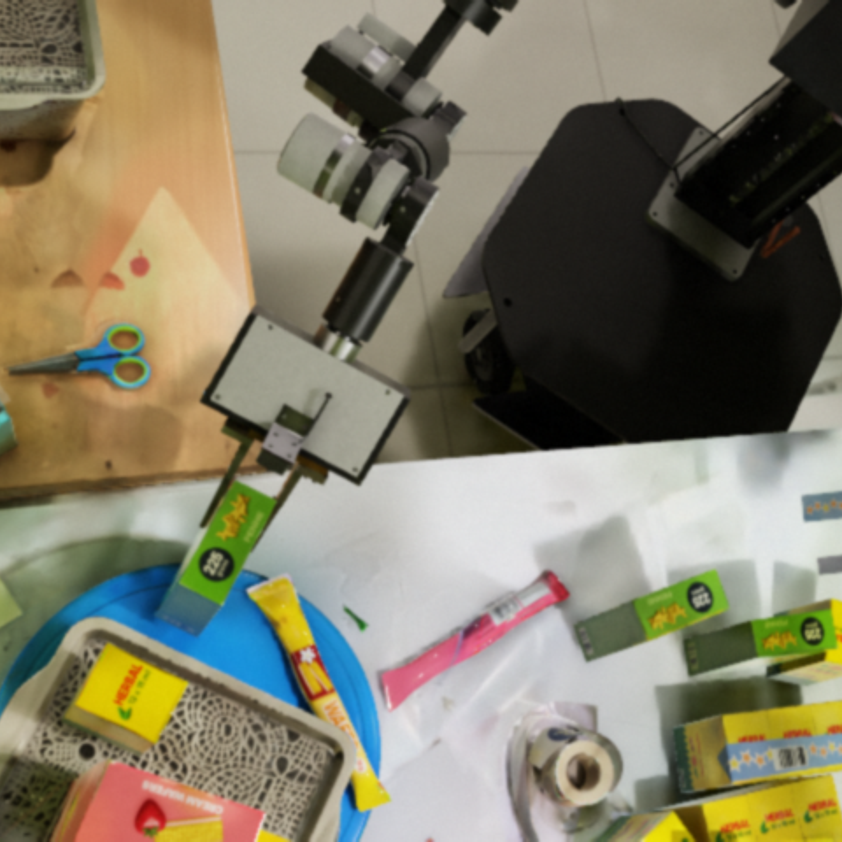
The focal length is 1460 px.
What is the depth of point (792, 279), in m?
2.235
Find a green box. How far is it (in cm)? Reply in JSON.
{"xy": [748, 649], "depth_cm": 139.2}
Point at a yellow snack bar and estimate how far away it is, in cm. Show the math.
Location: (281, 597)
Edges: (267, 580), (379, 805)
Span in the image = sqrt((379 - 267)^2 + (805 - 580)^2) = 251 px
True span ≈ 21.9 cm
Depth = focal length * true span / span in the image = 1460 * 21.9 / 251 = 127.4 cm
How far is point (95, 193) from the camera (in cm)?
137.6
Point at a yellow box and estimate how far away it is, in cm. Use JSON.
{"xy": [123, 697], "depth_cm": 102.1}
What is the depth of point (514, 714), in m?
1.418
